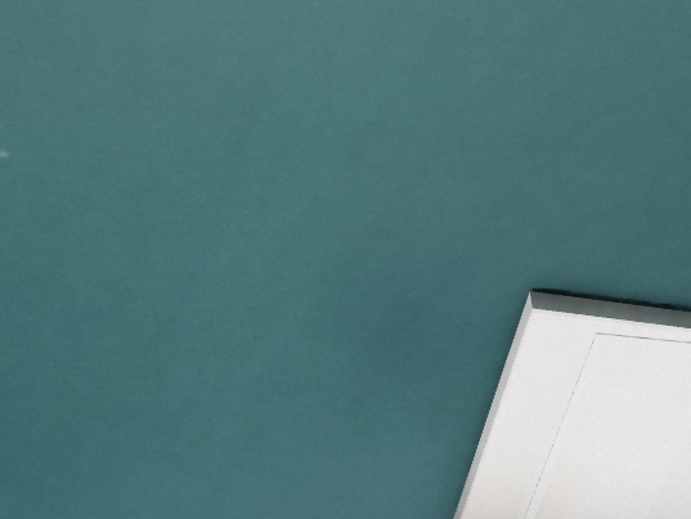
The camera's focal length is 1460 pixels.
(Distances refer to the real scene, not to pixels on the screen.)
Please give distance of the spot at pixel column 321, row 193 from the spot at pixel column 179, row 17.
It's about 45 mm.
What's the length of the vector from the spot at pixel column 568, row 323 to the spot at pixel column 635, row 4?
About 70 mm, straight-line.
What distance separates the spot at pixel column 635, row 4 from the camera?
It's roughly 242 mm from the lens.
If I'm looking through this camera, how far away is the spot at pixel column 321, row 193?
It's 270 mm away.
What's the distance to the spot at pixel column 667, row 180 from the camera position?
Estimated at 268 mm.
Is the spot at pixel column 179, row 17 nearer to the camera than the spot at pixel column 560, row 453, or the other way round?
That's the spot at pixel column 179, row 17.
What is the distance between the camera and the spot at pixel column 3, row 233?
Close to 276 mm.
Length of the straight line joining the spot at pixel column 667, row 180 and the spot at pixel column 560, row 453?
approx 72 mm
